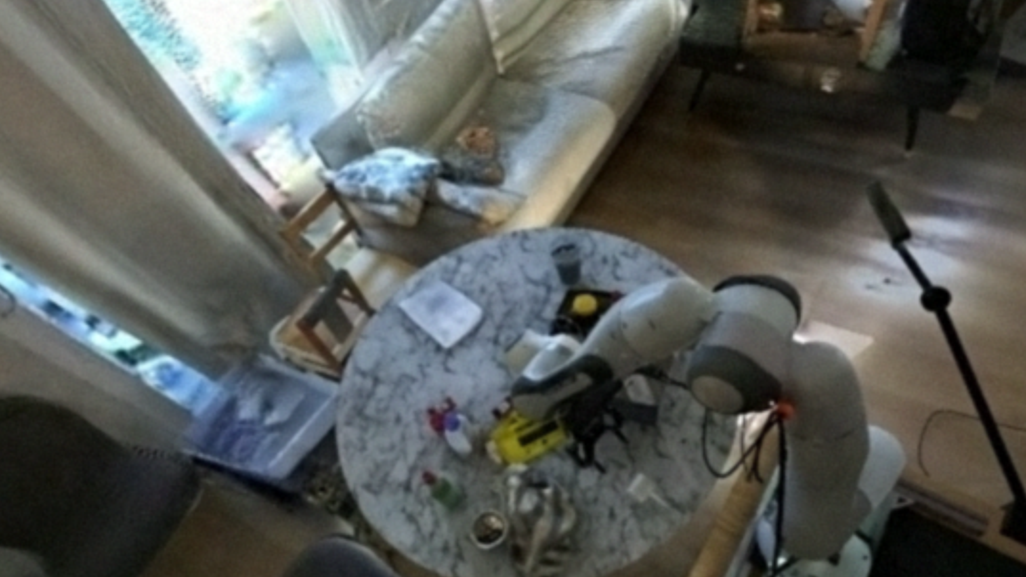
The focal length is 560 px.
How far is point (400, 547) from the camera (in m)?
1.278
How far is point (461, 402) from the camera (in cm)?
144.6
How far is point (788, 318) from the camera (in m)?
0.745
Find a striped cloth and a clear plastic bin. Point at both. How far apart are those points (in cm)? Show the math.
Striped cloth: at (537, 512), depth ≈ 119.0 cm
Clear plastic bin: at (279, 396), depth ≈ 228.0 cm
Gap across the image ≈ 112.2 cm
Depth gap = 228.0 - 119.0 = 109.0 cm
Straight-line distance = sqrt(gap across the image^2 + depth gap^2) = sqrt(112.2^2 + 109.0^2) = 156.4 cm
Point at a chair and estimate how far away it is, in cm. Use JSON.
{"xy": [88, 482], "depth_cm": 178.0}
